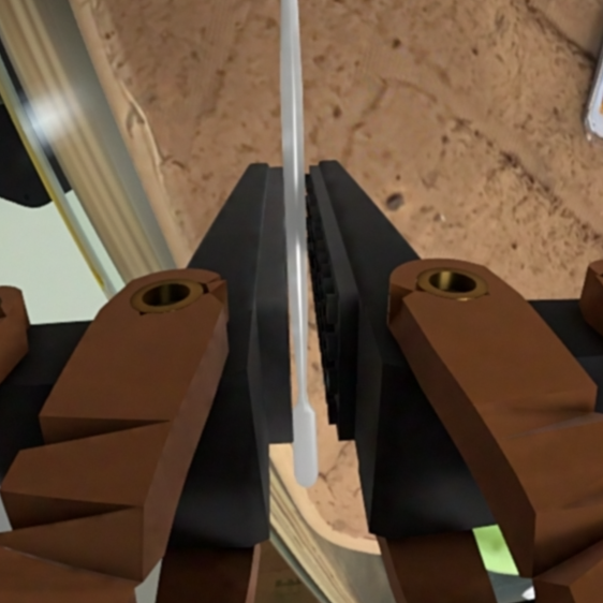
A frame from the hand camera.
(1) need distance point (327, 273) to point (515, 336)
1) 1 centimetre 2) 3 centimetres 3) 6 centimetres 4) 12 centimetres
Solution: 2
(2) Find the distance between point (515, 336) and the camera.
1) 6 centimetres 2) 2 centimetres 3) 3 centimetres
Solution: 3
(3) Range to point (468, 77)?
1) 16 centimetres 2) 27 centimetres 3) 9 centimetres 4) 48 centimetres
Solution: 1
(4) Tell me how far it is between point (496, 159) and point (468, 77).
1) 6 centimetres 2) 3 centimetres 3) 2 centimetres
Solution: 2
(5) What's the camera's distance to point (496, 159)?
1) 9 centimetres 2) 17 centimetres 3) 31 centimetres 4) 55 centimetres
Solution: 2
